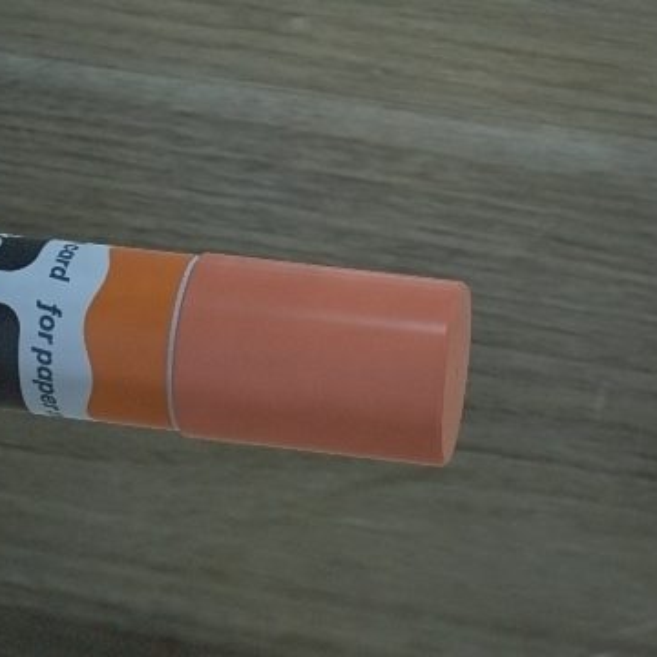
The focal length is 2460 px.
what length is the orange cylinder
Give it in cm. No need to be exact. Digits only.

4

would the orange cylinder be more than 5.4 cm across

No

